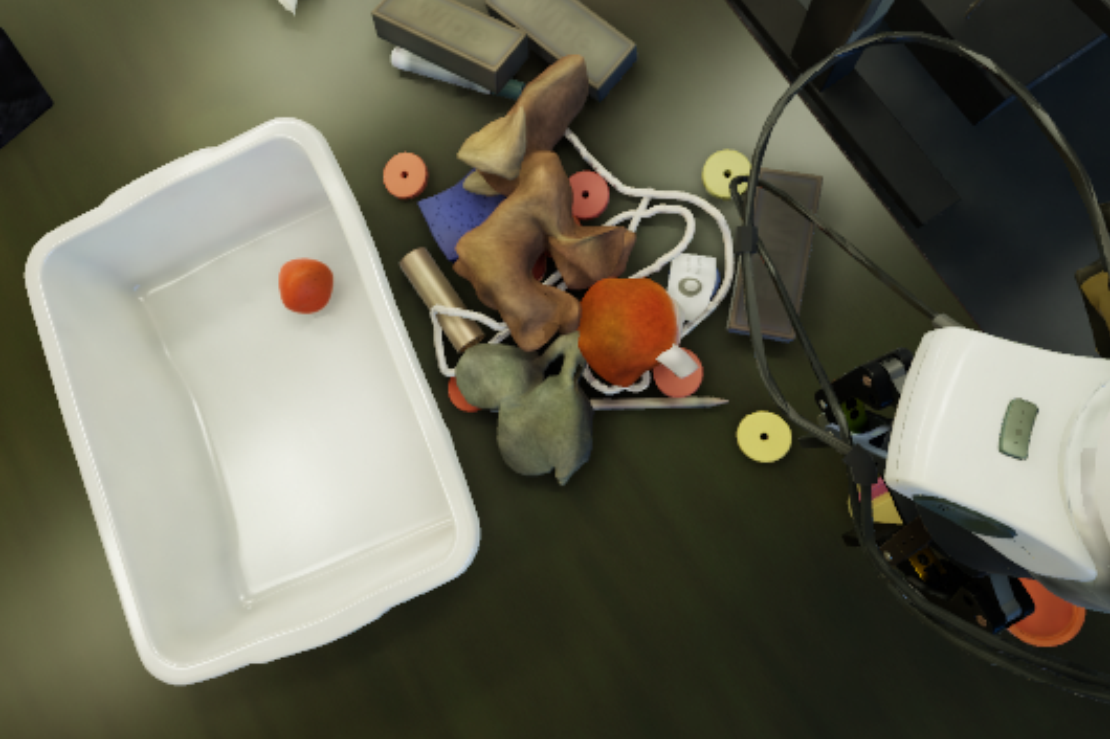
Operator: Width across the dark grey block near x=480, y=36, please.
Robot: 2.1in
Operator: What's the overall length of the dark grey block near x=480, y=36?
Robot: 5.1in
